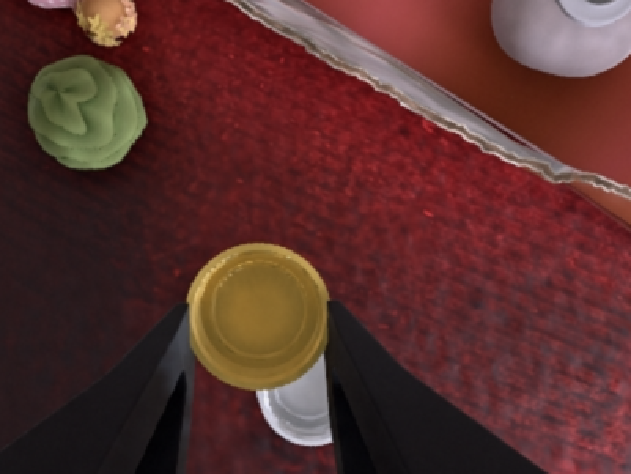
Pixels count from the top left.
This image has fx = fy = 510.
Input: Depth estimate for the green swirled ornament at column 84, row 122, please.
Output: Depth: 0.154 m.
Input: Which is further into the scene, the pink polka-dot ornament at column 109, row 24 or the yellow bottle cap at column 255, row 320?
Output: The farther one is the pink polka-dot ornament.
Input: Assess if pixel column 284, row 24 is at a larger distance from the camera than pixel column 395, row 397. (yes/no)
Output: Yes.
